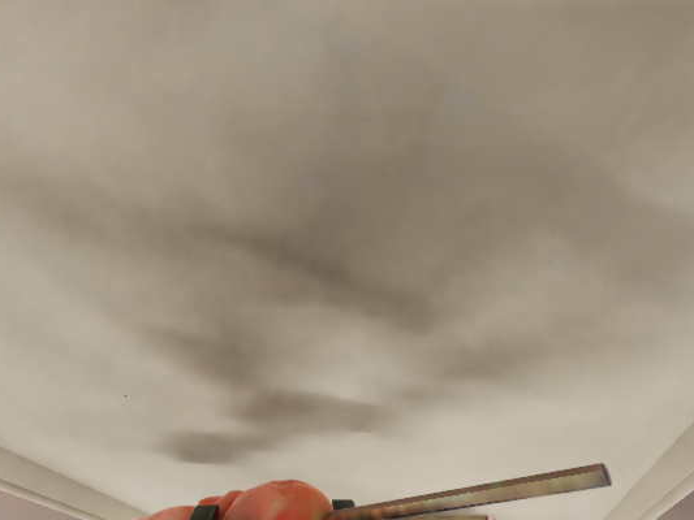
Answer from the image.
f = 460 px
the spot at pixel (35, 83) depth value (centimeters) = 6.4
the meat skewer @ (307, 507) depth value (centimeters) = 12.8
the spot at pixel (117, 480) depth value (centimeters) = 21.7
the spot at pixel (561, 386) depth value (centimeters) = 12.9
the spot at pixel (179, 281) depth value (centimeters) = 9.7
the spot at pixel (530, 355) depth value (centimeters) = 11.7
